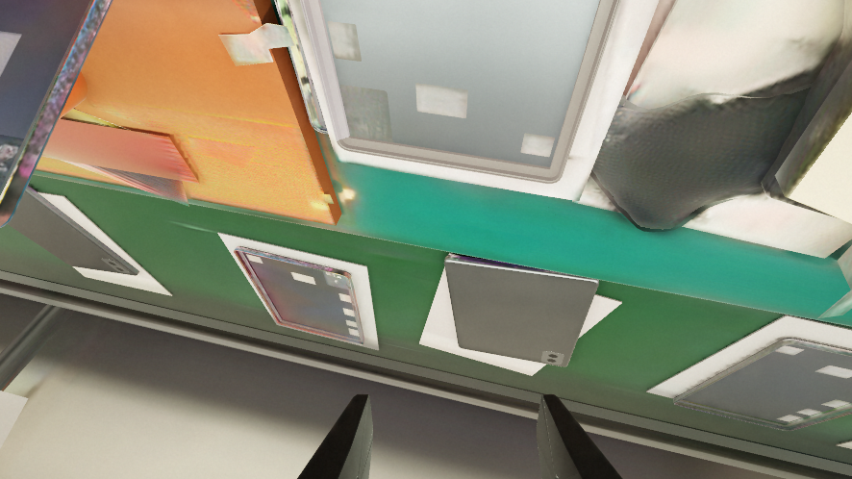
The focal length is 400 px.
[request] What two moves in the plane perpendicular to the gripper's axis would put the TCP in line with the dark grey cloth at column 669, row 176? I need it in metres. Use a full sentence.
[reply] To line the gripper up with the dark grey cloth at column 669, row 176 in its own frame, it should move 0.145 meters right and 0.013 meters down.
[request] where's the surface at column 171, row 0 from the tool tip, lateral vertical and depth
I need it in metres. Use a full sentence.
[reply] The arm brings its fingertips to the surface at column 171, row 0 by translating the gripper 0.168 meters left, 0.090 meters up and 0.208 meters forward.
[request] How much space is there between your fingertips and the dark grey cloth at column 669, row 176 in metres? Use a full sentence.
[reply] The distance separating the dark grey cloth from the fingertips is 0.230 meters.
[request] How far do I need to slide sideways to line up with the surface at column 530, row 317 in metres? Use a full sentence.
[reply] The lateral move that lines the hand up with the surface at column 530, row 317 is 0.108 meters right.
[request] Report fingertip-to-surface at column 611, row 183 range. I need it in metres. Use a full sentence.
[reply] Measured from the fingertips, the surface at column 611, row 183 is 0.232 meters away.
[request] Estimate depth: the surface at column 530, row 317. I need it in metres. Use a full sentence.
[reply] Relative to the camera, the surface at column 530, row 317 sits at a depth of 0.503 meters.
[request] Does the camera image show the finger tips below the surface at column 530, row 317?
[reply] Yes.
